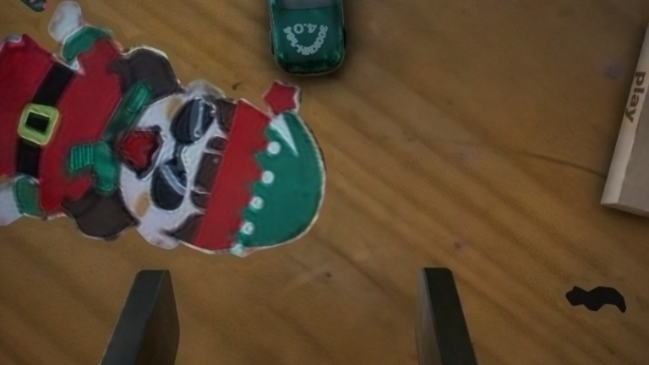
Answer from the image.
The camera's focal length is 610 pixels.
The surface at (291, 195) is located 8.7 centimeters from the end effector's fingertips.
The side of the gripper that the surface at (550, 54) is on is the right.
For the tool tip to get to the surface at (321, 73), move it 0.5 centimeters right, 1.4 centimeters up and 10.1 centimeters forward.
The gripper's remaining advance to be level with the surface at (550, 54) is 10.8 centimeters.
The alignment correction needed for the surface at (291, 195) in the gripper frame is 0.6 centimeters left and 2.7 centimeters down.
